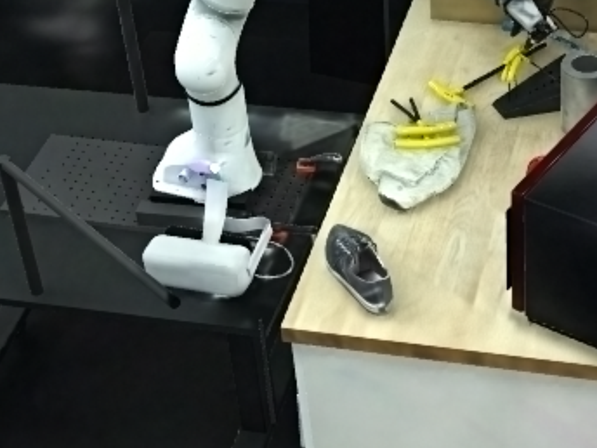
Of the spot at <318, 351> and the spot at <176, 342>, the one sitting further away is the spot at <176, 342>.
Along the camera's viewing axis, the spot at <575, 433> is 2.84 m out.
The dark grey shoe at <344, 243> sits 2.89 m from the camera.
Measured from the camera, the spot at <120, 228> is 3.28 m away.
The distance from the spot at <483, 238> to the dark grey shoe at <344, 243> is 0.27 m.
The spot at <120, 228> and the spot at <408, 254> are 0.66 m apart.
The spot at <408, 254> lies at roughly 2.95 m from the camera.
